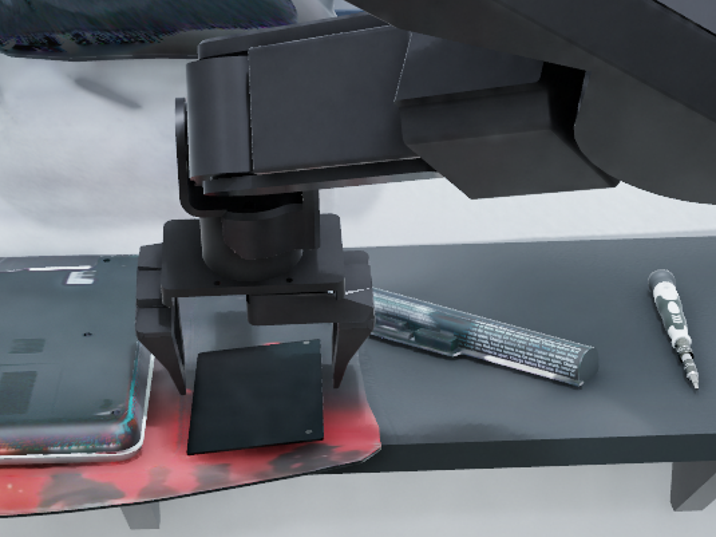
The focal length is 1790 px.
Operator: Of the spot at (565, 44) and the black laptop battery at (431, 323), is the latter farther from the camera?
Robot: yes
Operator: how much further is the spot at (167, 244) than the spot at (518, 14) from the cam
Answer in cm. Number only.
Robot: 35
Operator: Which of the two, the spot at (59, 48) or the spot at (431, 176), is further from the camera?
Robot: spot at (59, 48)
